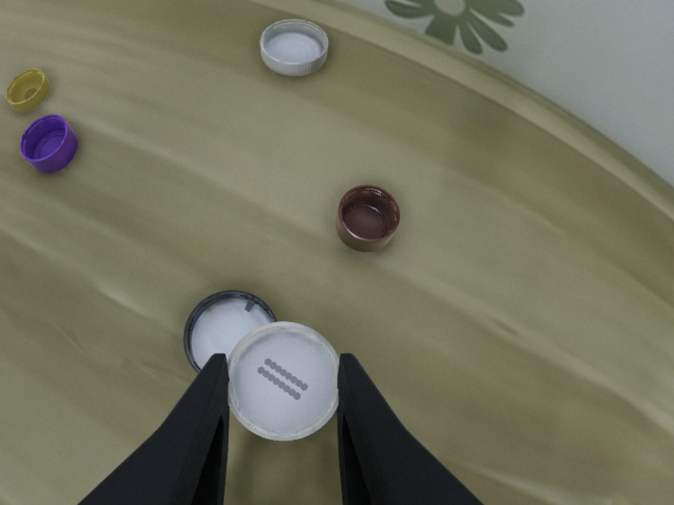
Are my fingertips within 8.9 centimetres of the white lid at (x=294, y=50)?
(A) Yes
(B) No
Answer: B
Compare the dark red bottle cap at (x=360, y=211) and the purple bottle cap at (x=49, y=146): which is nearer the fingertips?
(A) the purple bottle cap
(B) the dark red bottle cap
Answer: B
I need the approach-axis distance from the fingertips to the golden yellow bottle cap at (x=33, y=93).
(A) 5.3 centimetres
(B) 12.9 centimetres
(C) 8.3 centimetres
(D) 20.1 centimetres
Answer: D
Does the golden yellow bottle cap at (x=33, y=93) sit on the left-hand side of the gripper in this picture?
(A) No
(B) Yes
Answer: B
